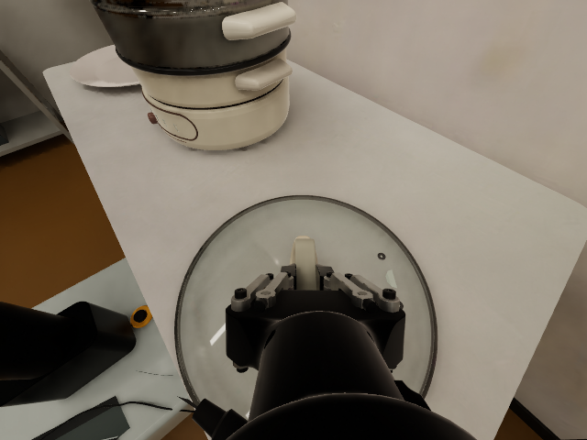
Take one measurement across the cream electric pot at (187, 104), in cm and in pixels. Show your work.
Real span ≈ 25.3 cm
Edge pixels: (146, 101), (288, 85)
Apparent span = √((288 − 146)² + (101 − 85)²) = 143 px
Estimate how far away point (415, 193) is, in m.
0.371
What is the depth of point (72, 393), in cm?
60.3
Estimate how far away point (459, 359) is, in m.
0.238
